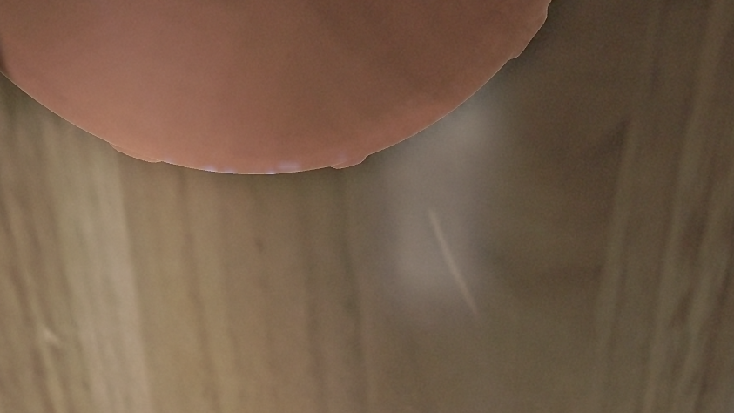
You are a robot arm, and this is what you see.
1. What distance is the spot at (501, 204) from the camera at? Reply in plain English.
From the viewpoint of this photo, the spot at (501, 204) is 12.6 centimeters away.
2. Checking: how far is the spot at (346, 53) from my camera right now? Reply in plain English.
The image puts the spot at (346, 53) at a depth of 9.6 centimeters.
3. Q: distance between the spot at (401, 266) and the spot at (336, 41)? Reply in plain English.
As the crow flies, the spot at (401, 266) to the spot at (336, 41) is 4.8 centimeters.
